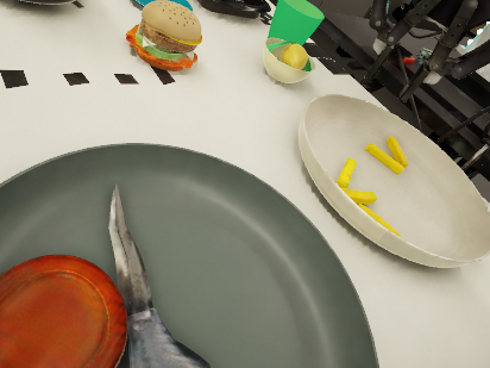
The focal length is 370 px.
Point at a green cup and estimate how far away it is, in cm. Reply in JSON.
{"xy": [290, 10], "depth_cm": 54.8}
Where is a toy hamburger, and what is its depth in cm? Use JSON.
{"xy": [177, 33], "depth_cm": 40.0}
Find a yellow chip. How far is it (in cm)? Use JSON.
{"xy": [350, 167], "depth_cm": 41.3}
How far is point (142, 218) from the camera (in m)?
0.267
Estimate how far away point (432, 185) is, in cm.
48.8
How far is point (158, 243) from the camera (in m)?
0.257
